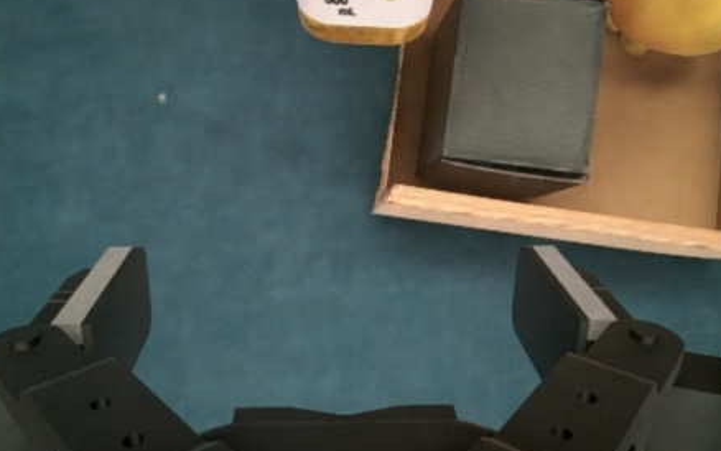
In camera coordinates, the black box at (522, 144) has a depth of 37.3 centimetres.
Point (313, 73) has a depth from the camera of 46.7 centimetres.
Measured from the camera, point (532, 180) is 39.3 centimetres away.
From the viewpoint of this photo, point (336, 339) is 45.8 centimetres away.
